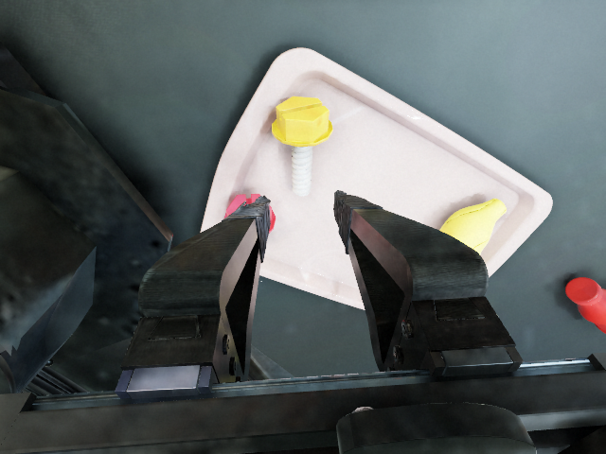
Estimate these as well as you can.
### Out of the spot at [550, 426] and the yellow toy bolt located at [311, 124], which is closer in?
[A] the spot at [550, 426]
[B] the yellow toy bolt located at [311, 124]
A

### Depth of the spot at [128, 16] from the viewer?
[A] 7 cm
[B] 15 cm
B

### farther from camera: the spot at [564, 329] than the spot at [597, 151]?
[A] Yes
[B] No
A

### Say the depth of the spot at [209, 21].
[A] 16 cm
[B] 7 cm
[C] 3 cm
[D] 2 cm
A

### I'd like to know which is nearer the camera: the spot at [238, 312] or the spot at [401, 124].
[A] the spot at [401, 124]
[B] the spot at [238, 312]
B

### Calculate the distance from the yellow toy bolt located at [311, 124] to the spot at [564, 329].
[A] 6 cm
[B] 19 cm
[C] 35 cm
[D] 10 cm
C

